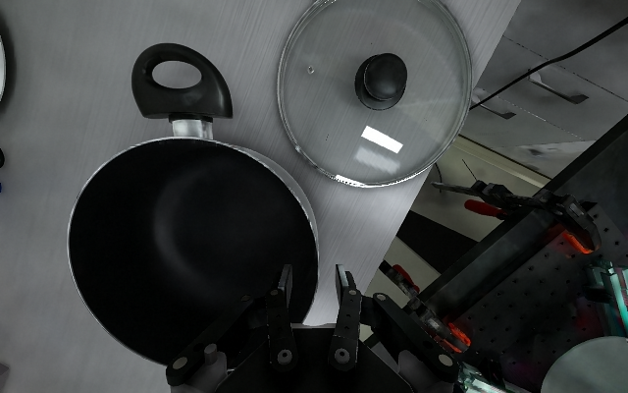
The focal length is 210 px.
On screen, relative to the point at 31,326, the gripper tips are higher.
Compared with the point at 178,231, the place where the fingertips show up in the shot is lower.
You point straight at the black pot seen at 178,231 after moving 20cm to the left and 0cm up.
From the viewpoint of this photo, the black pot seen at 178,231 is 30cm away.
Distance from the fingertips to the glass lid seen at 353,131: 17cm.
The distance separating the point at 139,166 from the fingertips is 21cm.
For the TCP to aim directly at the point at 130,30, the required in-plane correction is 23cm to the left and 26cm up.
